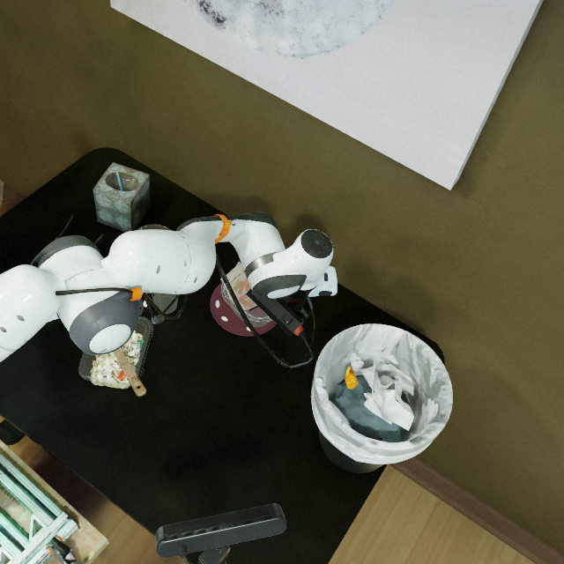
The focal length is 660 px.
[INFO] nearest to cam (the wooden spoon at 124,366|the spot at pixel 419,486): the wooden spoon at 124,366
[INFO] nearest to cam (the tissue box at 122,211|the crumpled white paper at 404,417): the crumpled white paper
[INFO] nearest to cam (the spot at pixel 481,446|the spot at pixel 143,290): the spot at pixel 143,290
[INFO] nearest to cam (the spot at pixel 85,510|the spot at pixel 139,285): the spot at pixel 139,285
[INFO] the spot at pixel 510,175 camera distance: 1.3 meters
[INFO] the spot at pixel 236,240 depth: 1.3 meters
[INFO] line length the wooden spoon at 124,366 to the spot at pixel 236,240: 0.4 meters
